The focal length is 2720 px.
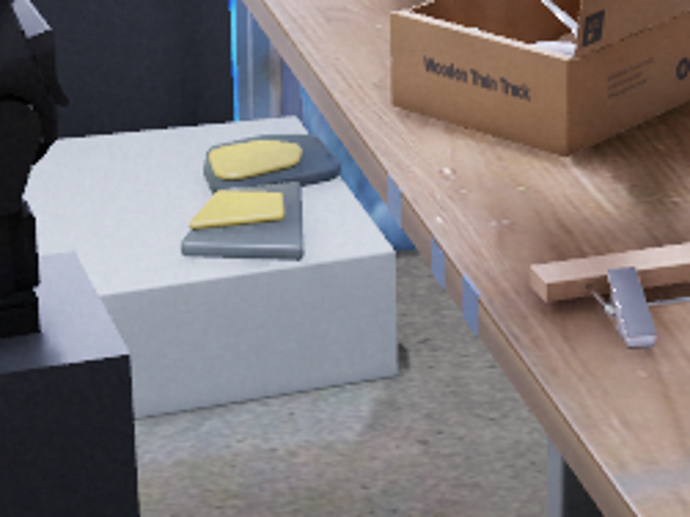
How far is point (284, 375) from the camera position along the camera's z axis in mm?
3245

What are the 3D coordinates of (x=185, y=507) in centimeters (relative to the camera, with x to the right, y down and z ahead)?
(-17.5, 27.4, 301.6)

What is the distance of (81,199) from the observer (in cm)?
339.0

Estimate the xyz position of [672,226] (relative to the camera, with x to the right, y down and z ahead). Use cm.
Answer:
(18.6, -1.8, 153.7)

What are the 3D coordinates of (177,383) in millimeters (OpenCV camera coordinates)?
(-196, 146, 3206)

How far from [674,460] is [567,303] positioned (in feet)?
0.601

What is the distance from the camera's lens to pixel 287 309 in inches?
126.46

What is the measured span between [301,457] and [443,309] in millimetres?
430

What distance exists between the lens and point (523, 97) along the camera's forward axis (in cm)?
164.3

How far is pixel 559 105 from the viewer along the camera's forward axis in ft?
5.333

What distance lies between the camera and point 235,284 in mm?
3179

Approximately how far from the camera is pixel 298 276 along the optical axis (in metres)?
3.200

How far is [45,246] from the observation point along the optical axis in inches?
128.34

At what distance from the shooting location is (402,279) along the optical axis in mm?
3560
